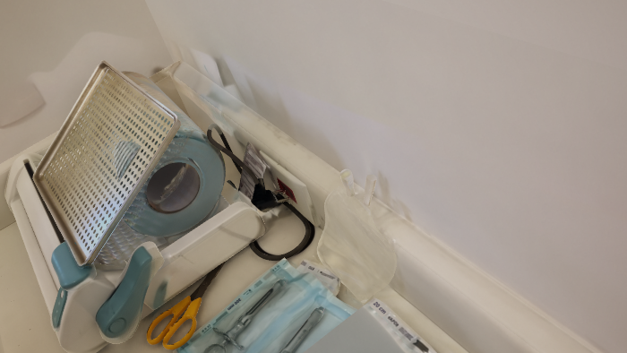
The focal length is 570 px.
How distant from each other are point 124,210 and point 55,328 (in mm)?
170

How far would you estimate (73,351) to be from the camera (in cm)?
71.4

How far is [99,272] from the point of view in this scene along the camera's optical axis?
710 millimetres

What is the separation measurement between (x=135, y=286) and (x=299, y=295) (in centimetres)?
20.1

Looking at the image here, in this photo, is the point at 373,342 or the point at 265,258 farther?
the point at 265,258

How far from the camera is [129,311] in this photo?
70.2 cm

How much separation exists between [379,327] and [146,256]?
0.957 ft

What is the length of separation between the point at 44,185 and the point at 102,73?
7.77 inches

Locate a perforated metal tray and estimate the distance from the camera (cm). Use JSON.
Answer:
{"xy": [59, 215], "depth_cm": 80.1}

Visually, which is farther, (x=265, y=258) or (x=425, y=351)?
(x=265, y=258)

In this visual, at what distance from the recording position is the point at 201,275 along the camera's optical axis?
78.4cm

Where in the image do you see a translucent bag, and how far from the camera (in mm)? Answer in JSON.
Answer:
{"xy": [363, 264], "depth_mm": 667}

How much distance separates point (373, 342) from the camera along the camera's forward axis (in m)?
0.622

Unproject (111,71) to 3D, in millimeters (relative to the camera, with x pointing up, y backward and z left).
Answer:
(164, -878, 315)

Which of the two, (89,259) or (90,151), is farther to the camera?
(90,151)

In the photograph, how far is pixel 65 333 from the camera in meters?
0.698

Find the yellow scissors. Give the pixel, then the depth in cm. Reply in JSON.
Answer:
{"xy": [178, 307], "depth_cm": 75.1}

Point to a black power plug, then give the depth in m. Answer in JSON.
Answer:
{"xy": [261, 196], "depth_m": 0.810}

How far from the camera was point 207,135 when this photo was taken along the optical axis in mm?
785

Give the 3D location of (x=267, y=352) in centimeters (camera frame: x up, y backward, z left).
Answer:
(-20.5, -66.1, 5.4)

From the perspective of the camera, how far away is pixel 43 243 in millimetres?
807
